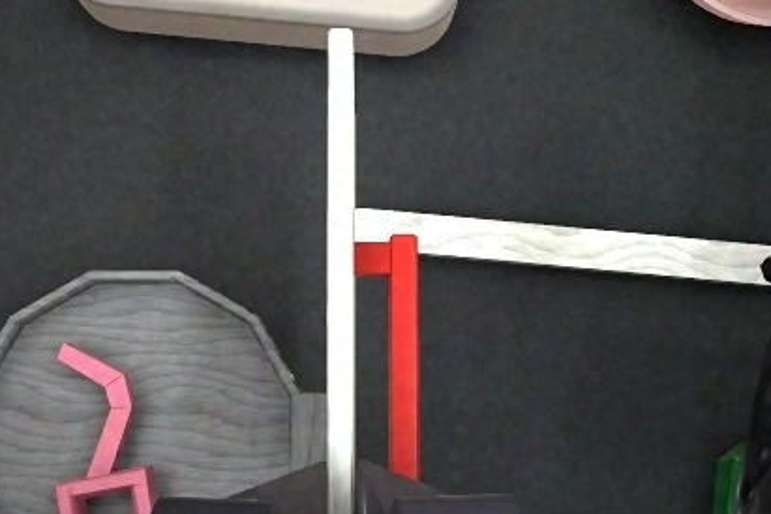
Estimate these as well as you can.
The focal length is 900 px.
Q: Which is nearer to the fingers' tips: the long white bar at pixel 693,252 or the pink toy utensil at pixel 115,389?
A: the pink toy utensil
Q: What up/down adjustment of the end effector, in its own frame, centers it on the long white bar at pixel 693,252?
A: 3.2 cm up
